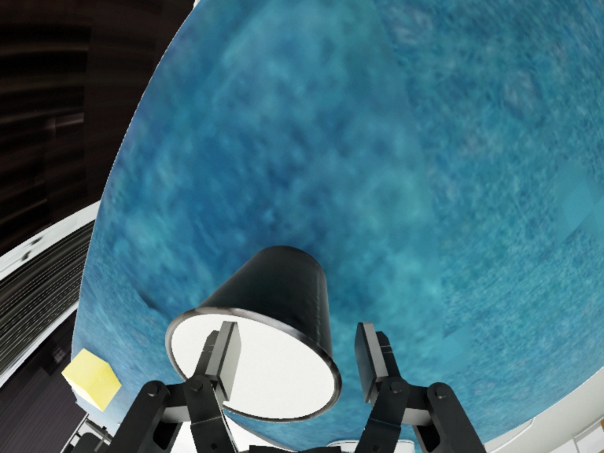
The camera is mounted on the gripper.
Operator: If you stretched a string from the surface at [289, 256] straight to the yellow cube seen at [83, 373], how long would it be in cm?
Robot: 43.9 cm
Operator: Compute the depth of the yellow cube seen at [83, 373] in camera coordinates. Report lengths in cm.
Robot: 30.1 cm
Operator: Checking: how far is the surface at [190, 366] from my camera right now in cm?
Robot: 13.2 cm
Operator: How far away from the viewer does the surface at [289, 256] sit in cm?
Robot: 16.8 cm
